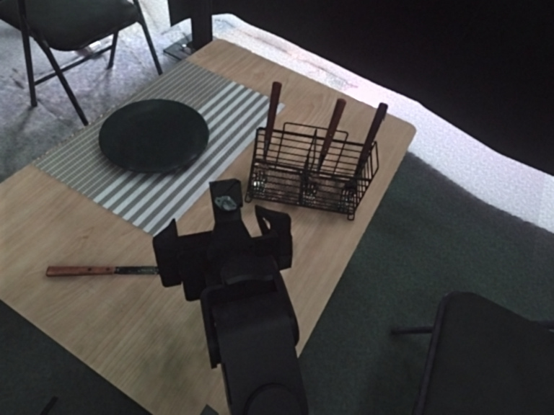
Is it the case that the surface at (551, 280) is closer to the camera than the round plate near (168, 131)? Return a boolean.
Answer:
false
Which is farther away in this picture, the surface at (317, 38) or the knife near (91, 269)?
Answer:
The surface at (317, 38) is the farther one.
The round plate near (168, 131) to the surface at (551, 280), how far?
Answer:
Approximately 1516 millimetres.
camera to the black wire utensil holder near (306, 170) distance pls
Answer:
Its depth is about 579 millimetres.
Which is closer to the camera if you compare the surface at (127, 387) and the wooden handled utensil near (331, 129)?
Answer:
The surface at (127, 387) is closest.
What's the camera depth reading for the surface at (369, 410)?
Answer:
It's 1054 millimetres away.
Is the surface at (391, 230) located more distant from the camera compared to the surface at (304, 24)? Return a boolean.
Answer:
false
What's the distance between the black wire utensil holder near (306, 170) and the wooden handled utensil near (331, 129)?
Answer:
About 83 millimetres, straight-line.
